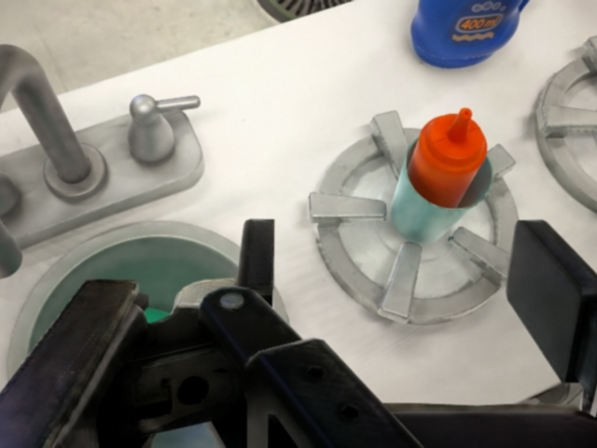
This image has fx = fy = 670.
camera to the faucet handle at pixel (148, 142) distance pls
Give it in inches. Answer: 15.7in.
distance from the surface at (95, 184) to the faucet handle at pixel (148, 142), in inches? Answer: They're about 1.7in apart.
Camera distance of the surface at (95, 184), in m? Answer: 0.408m.
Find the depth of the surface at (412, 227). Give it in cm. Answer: I'd say 39.6cm.
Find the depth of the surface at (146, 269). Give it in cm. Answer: Around 44.3cm.
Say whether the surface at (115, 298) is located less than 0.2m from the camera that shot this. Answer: Yes.
